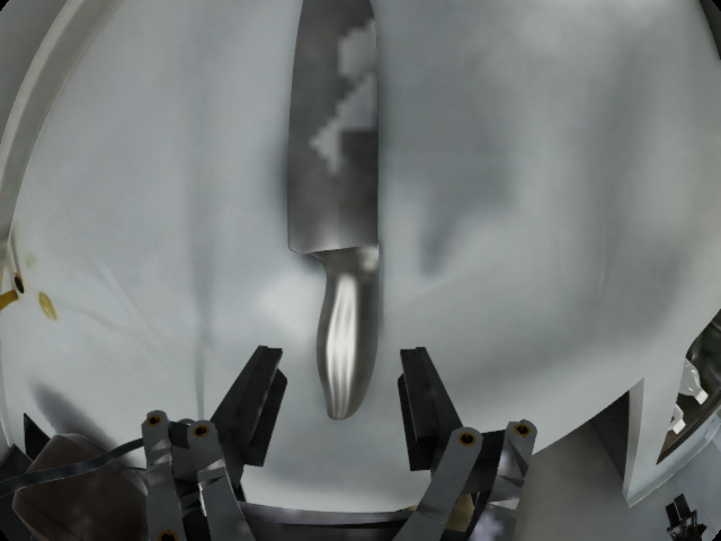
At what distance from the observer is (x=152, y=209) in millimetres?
164

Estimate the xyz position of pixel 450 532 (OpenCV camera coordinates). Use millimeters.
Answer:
(22, 66, 54)

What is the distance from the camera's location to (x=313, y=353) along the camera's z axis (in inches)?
8.23

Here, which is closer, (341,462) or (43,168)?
(43,168)

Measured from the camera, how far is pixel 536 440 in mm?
270

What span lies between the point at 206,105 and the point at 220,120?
1.3 centimetres

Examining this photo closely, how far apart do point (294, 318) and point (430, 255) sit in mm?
96

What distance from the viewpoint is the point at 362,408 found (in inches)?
9.21

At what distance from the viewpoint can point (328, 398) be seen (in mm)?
203

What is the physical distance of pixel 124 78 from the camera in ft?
0.41

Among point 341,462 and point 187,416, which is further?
point 341,462

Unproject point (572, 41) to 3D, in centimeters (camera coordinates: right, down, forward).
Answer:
(13.1, -14.2, 11.8)

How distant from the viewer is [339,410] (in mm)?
208

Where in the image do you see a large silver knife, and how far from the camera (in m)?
[325, 109], 0.139 m

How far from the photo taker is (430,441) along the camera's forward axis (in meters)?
0.09

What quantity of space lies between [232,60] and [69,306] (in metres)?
0.27

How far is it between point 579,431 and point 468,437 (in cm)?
133.6

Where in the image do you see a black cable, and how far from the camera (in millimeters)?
(113, 455), 92 millimeters

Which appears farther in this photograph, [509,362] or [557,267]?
[509,362]
